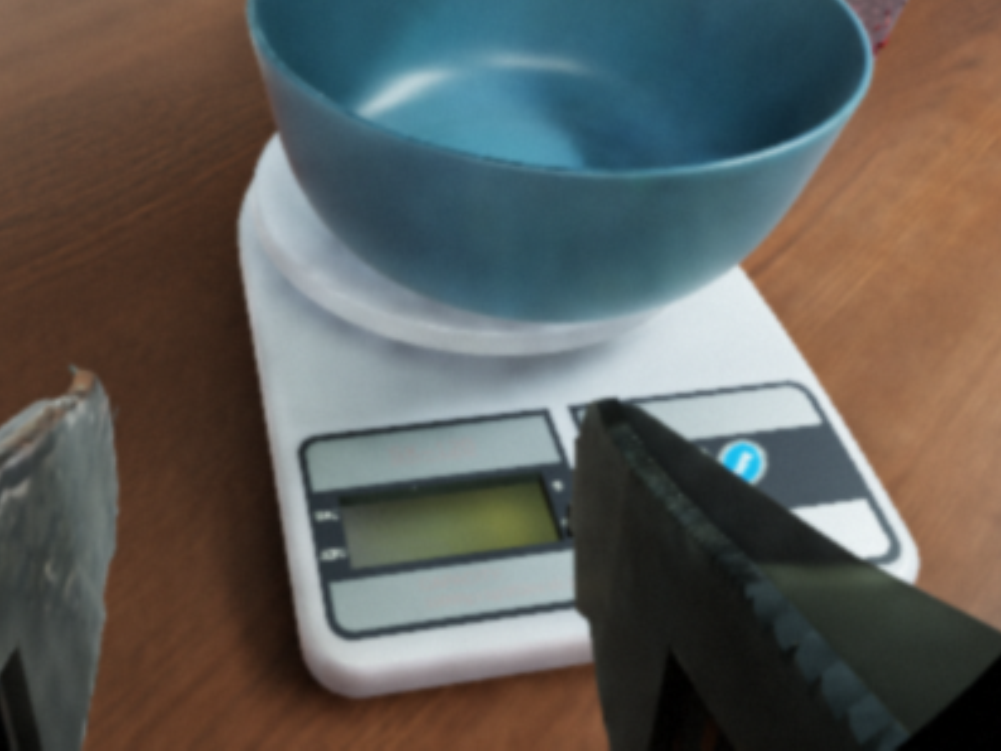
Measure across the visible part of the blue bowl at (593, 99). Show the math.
Actual size ≈ 15.0 cm
Edges: (269, 108), (857, 108)
Size in pixels = 857 - 269 = 588 px
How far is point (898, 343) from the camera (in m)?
0.351
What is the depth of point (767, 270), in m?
0.378
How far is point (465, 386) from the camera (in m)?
0.299
